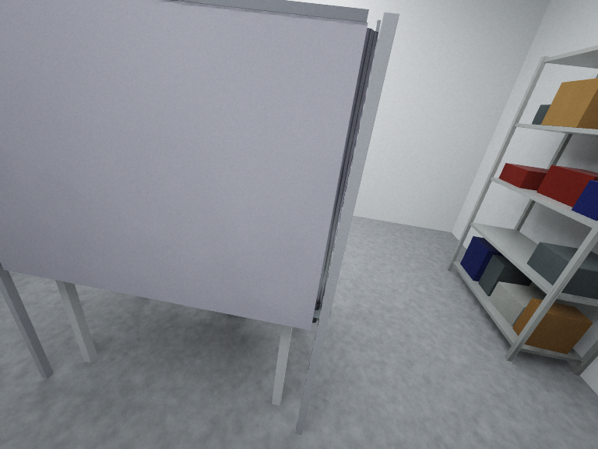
State how much farther from the camera pixel (5, 319) is than pixel (205, 238). (Unit: centimetres) A rough figure will do. Format: JSON -> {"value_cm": 69}
State how much farther from the camera pixel (392, 354) is than pixel (149, 430). (Unit: centimetres) A rough figure will do. Format: JSON -> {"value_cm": 49}
State how much farther from the camera pixel (217, 352) is than pixel (93, 46). (Unit: centimetres) A rough figure will do. Format: JSON -> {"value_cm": 85}
Tell me the distance between the camera and pixel (225, 279). (Unit: centimetres) A rough figure will do. Format: JSON -> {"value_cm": 81}
How far is pixel (392, 354) away from pixel (93, 46) in centimetres? A rough figure will do. Format: JSON -> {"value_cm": 186}
How far is pixel (217, 352) away from pixel (205, 238) in centimetres? A rough figure will do. Format: JSON -> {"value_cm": 96}
